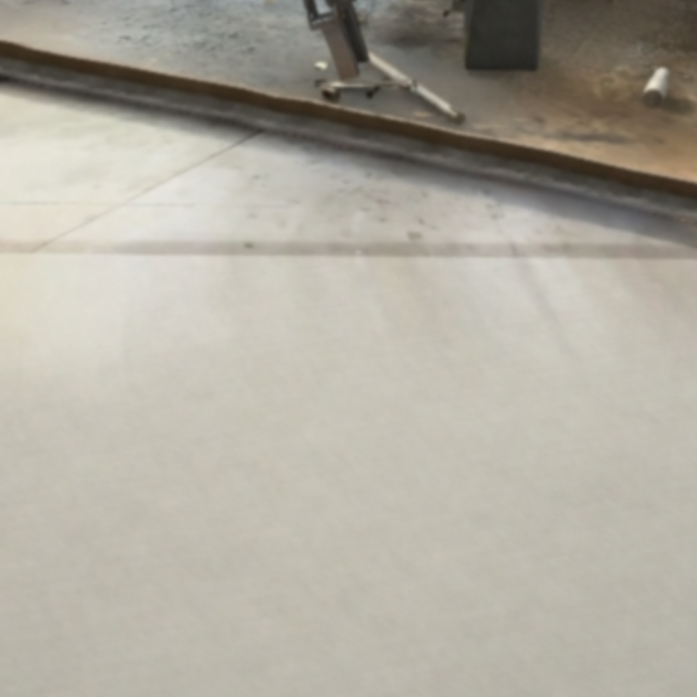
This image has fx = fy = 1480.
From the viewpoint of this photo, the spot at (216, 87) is 1.5 metres away.
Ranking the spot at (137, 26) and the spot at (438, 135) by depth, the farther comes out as the spot at (137, 26).
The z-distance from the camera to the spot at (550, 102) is 1.6 metres.
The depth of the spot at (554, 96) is 1.6 metres.
